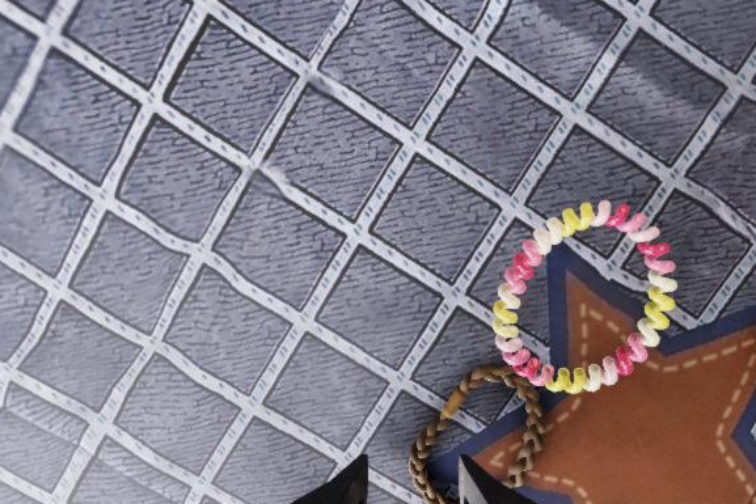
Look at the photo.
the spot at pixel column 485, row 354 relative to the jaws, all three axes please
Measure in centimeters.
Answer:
right 2.8 centimeters; up 4.2 centimeters; forward 0.8 centimeters
